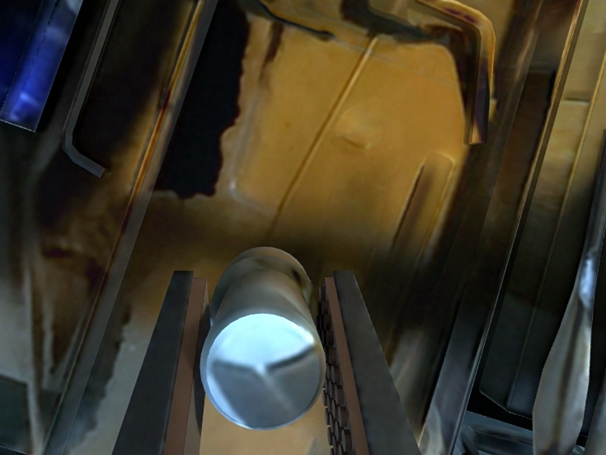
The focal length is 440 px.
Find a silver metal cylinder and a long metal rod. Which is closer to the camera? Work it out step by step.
Silver metal cylinder: at (279, 383), depth ≈ 7.5 cm
Long metal rod: at (602, 443), depth ≈ 23.0 cm
Compare the depths: 7.5 < 23.0
Closer: silver metal cylinder
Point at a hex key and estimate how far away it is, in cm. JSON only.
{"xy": [97, 49], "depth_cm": 20.7}
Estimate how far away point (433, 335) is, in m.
0.227
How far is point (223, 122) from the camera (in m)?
0.226
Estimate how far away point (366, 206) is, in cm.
22.8
